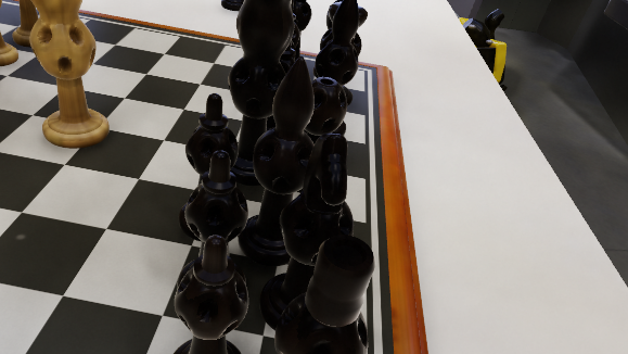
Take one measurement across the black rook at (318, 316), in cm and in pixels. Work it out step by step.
Real size ~ 2.3 cm
Opposite edges: (286, 308), (367, 330)
Apparent size = sqrt((367 - 286)**2 + (330 - 308)**2) = 84 px
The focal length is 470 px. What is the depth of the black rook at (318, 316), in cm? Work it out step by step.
Distance from the camera = focal length * real size / apparent size = 470 * 2.3 / 84 = 12.9 cm
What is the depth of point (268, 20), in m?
0.21
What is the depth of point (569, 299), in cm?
24.0
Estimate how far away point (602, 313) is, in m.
0.24
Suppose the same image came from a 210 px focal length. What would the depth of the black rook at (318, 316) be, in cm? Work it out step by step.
Distance from the camera = focal length * real size / apparent size = 210 * 2.3 / 84 = 5.7 cm
